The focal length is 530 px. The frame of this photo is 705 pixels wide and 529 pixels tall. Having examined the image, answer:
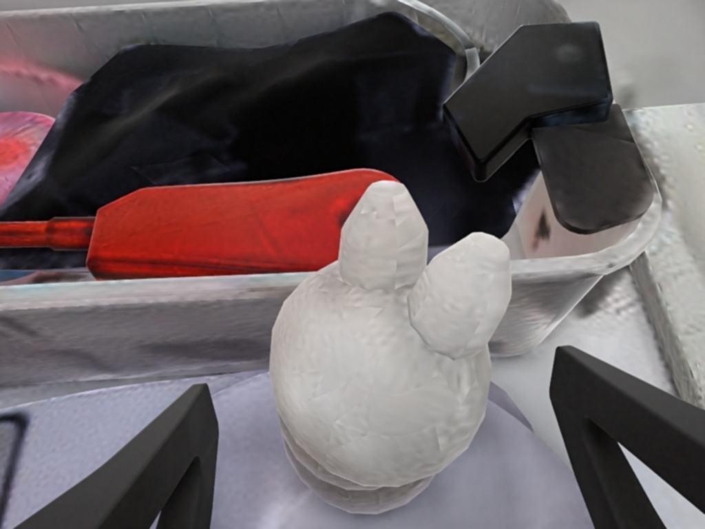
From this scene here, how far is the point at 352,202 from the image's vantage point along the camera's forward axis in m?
0.146

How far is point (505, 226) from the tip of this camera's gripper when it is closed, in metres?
0.065

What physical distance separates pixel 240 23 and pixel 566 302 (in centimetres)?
14.9

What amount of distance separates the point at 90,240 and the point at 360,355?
105 mm

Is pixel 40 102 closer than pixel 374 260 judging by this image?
No

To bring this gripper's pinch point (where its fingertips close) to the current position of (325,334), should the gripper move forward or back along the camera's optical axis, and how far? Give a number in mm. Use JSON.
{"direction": "back", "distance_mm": 35}

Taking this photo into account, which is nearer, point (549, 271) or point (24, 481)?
point (549, 271)

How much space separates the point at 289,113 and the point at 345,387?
109 millimetres

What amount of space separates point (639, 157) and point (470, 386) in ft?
0.290

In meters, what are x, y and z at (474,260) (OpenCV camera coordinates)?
(0.017, -0.001, 0.072)

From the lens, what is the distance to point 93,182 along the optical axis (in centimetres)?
16.2

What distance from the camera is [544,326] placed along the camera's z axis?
0.157 metres

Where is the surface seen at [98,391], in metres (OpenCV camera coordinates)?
(-0.076, 0.038, 0.159)

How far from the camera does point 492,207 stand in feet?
0.509

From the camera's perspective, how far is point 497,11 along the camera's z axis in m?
0.196

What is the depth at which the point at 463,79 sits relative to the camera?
0.719 ft

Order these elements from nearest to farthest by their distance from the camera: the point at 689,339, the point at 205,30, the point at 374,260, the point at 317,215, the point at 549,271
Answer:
the point at 374,260 < the point at 549,271 < the point at 317,215 < the point at 689,339 < the point at 205,30

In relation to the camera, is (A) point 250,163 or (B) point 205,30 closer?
(A) point 250,163

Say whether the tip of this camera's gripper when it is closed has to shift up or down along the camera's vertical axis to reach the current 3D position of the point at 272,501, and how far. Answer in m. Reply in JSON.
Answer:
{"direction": "down", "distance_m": 0.031}

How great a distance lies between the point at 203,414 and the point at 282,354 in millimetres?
33

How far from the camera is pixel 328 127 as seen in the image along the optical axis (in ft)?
0.531

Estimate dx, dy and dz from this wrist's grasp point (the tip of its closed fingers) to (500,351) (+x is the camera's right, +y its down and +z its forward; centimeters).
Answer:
(4.2, 0.2, 6.0)

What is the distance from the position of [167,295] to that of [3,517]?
8.1 cm

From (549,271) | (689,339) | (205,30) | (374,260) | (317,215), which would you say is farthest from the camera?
(205,30)

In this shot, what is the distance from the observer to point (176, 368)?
6.82 inches

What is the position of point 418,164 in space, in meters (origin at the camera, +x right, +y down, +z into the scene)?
(0.020, -0.030, 0.161)

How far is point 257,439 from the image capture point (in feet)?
0.456
